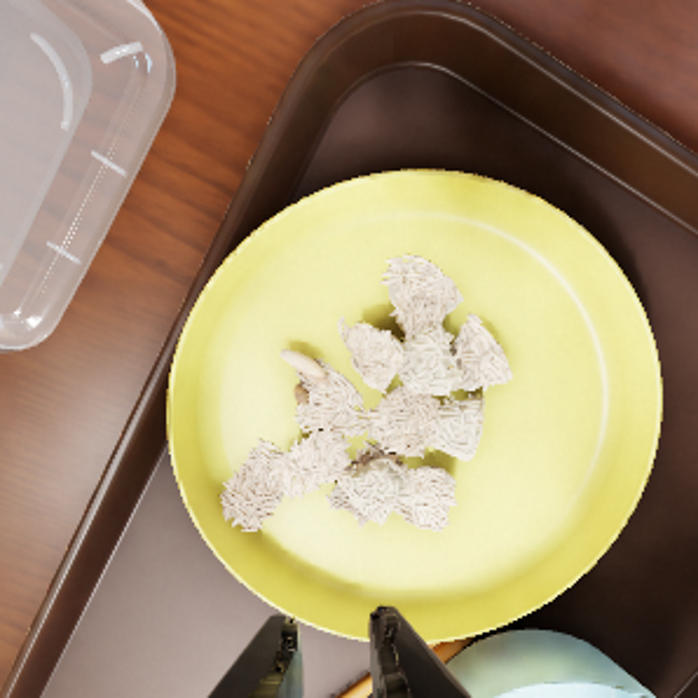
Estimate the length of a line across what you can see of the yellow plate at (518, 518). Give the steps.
Real size ≈ 18.8 cm
Edges: (240, 580), (587, 233)
Apparent size = √((587 − 240)² + (580 − 233)²) = 491 px
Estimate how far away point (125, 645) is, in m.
0.25
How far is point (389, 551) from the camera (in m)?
0.23
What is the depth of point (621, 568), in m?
0.24
